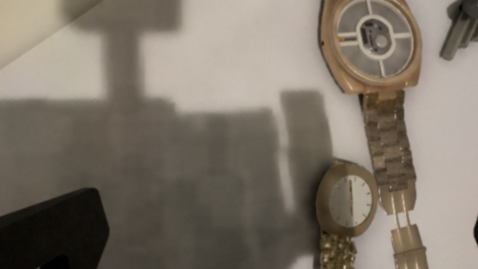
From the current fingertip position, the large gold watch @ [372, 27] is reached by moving forty-five millimetres right, twenty-five millimetres up and one hundred thirteen millimetres forward.
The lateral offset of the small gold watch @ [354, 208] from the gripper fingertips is thirty-one millimetres right.
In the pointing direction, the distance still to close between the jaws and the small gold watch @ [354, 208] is fifty-nine millimetres.
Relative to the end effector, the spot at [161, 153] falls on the left.
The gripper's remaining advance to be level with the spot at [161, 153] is sixty-four millimetres.
